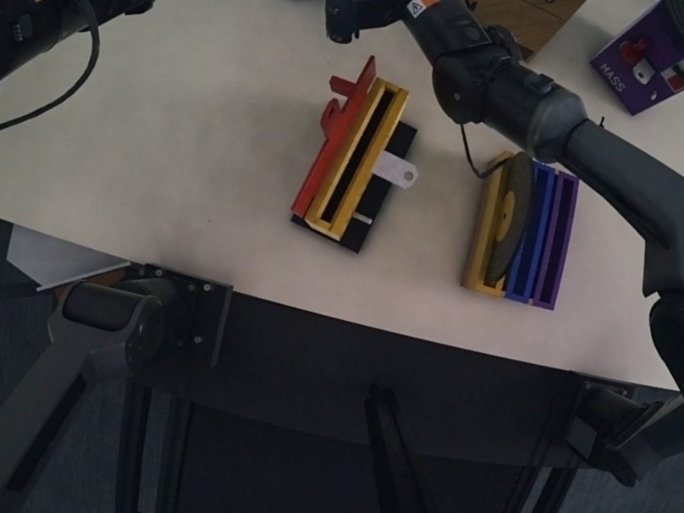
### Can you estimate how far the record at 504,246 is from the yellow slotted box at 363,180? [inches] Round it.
6 inches

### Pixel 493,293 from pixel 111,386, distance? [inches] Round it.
53 inches

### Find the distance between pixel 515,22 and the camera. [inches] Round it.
17 inches

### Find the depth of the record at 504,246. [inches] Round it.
16 inches

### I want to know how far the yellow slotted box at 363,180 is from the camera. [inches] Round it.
16 inches

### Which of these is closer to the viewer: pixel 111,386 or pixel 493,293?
pixel 493,293

